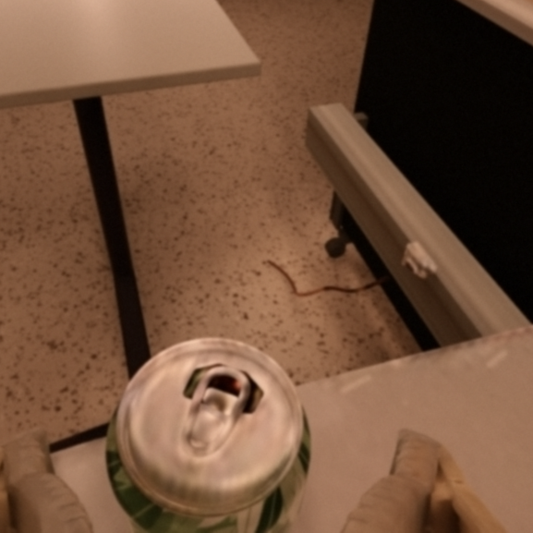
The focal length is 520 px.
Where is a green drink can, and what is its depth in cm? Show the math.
Position in the image: (217, 467)
Opposite edges: (107, 435), (310, 435)
Size in pixels = 310 - 107 = 203 px
True size: about 5.9 cm
Depth = focal length * true size / size in pixels = 520 * 5.9 / 203 = 15.1 cm
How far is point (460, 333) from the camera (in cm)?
81.6
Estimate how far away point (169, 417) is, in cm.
15.0
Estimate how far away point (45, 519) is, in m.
0.10
